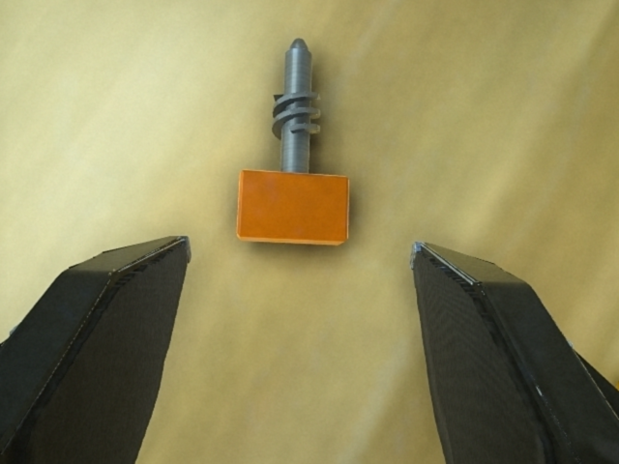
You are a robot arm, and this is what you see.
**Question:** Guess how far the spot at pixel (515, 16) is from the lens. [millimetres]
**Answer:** About 122 millimetres.

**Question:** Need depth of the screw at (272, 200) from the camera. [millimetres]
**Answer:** About 102 millimetres.

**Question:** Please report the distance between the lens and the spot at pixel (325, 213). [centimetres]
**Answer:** About 10.3 centimetres.

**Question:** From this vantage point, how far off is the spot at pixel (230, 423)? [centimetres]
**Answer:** About 10.6 centimetres.

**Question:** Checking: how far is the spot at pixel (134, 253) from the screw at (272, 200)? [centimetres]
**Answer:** About 3.9 centimetres.

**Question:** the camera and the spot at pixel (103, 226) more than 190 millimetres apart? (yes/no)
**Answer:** No.

